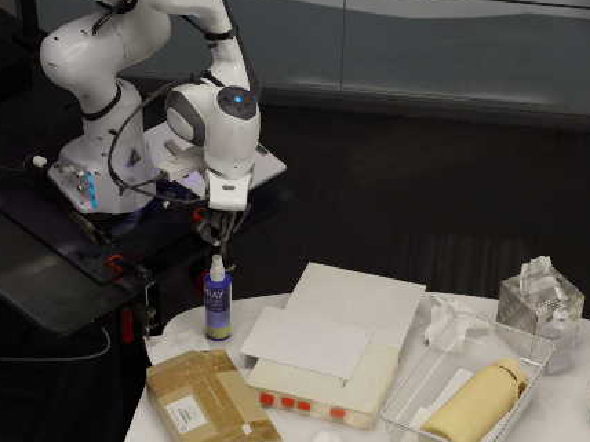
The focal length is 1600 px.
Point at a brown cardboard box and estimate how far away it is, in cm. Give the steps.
Location: (199, 402)
Endpoints: (170, 438), (251, 391)
Apparent size = √((251 − 170)² + (438 − 391)²) = 94 px
Physical size ≈ 16.7 cm
Depth = focal length × physical size ÷ apparent size = 1600 × 16.7 ÷ 94 = 284.3 cm
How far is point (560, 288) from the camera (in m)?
2.965
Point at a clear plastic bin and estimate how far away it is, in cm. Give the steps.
Location: (441, 375)
Endpoints: (415, 363), (512, 427)
Apparent size = √((512 − 415)² + (427 − 363)²) = 116 px
Physical size ≈ 20.4 cm
Depth = focal length × physical size ÷ apparent size = 1600 × 20.4 ÷ 116 = 281.4 cm
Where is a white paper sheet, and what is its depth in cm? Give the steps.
Location: (326, 349)
Endpoints: (252, 328), (361, 355)
Apparent size = √((361 − 252)² + (355 − 328)²) = 112 px
Physical size ≈ 21.5 cm
Depth = focal length × physical size ÷ apparent size = 1600 × 21.5 ÷ 112 = 307.1 cm
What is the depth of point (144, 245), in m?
3.023
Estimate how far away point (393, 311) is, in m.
3.036
